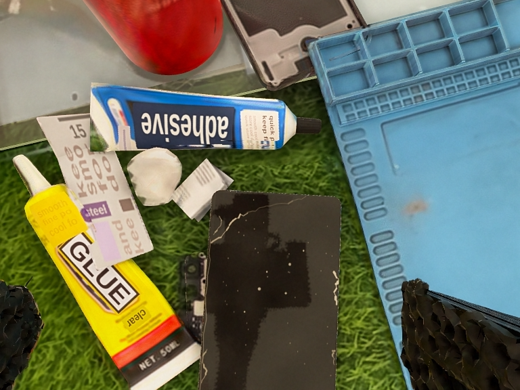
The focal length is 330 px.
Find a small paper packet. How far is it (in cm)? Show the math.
Location: (203, 187)
Edges: (183, 210), (218, 169)
Size in pixels = sqrt((218 - 183)^2 + (210 - 169)^2) = 54 px
Actual size: about 3.3 cm
Distance = focal length * actual size / size in pixels = 330 * 3.3 / 54 = 20.2 cm
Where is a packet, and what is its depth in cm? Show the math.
Location: (104, 179)
Edges: (68, 115), (125, 259)
Size in pixels = sqrt((125 - 68)^2 + (259 - 115)^2) = 155 px
Actual size: about 9.2 cm
Distance = focal length * actual size / size in pixels = 330 * 9.2 / 155 = 19.6 cm
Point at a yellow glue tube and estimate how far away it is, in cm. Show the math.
Location: (113, 310)
Edges: (21, 167), (173, 377)
Size in pixels = sqrt((173 - 21)^2 + (377 - 167)^2) = 259 px
Actual size: about 14.5 cm
Distance = focal length * actual size / size in pixels = 330 * 14.5 / 259 = 18.5 cm
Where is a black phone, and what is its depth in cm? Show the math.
Location: (261, 267)
Edges: (205, 289), (338, 293)
Size in pixels = sqrt((338 - 205)^2 + (293 - 289)^2) = 133 px
Actual size: about 7.4 cm
Distance = focal length * actual size / size in pixels = 330 * 7.4 / 133 = 18.4 cm
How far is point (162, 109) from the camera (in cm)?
19.2
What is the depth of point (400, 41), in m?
0.201
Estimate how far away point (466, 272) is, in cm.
19.7
